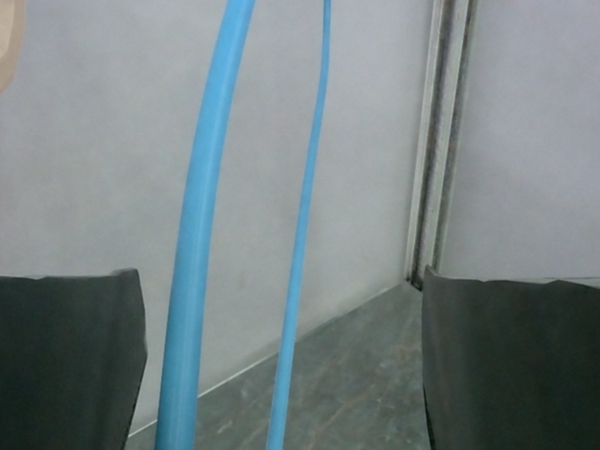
| the thin blue hanger at (199, 224) distance from lens | 75 millimetres |
| farther from viewpoint pixel (85, 309) vs pixel (354, 365) | pixel (354, 365) |
| pixel (132, 444) depth (from camera) | 568 millimetres |
